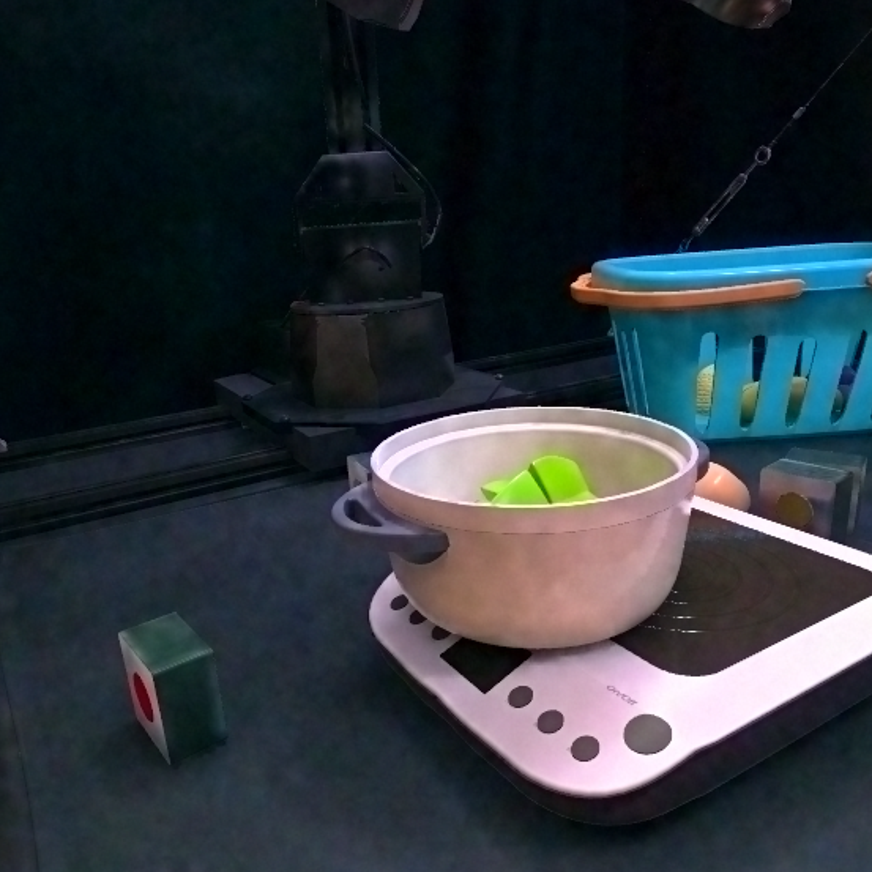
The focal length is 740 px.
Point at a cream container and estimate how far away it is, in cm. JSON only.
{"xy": [439, 529], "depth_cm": 23.3}
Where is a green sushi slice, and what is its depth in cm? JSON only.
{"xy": [175, 711], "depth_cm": 25.3}
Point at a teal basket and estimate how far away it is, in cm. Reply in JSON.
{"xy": [816, 295], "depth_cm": 48.9}
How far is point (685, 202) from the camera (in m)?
0.836
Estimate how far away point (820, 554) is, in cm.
29.9
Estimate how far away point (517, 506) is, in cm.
21.9
